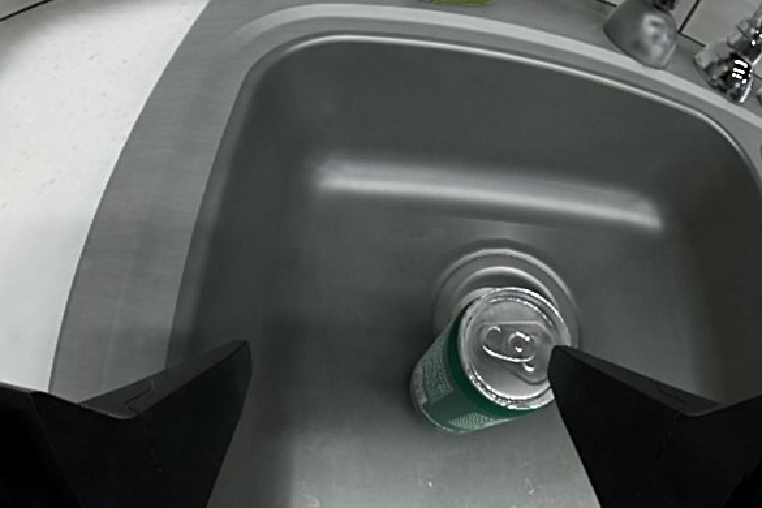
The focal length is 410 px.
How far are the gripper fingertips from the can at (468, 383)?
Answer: The gap between the jaw tips and the can at (468, 383) is about 5.6 centimetres.
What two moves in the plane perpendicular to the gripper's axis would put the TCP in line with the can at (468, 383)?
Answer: In the end effector's frame, pointing the fingers straight at the can at (468, 383) calls for a shift of 2.9 centimetres right and 3.1 centimetres down.
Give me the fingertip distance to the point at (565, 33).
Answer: The distance from the fingertips to the point at (565, 33) is 25.3 centimetres.
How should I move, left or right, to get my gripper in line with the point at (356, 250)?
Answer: With respect to the fingers, the point at (356, 250) is located on the left.
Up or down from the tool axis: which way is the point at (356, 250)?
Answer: For pointing at the point at (356, 250), the required vertical shift in the tool frame is down.
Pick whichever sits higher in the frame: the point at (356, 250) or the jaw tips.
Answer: In the frame, the point at (356, 250) appears higher than the jaw tips.
